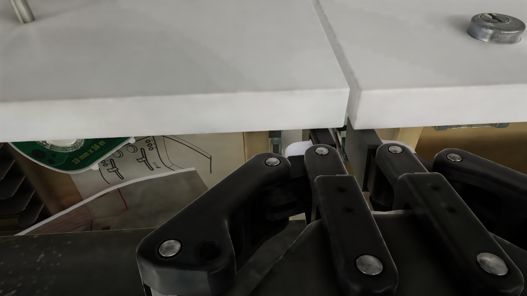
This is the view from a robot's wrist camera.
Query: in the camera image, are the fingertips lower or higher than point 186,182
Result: higher
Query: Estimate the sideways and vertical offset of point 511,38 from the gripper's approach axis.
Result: 78 mm right, 41 mm up
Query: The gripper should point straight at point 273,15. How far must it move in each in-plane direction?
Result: 27 mm left, 46 mm up
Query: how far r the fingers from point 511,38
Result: 88 mm
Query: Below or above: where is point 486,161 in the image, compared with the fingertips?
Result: below
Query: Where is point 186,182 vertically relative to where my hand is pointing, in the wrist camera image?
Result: 97 mm down
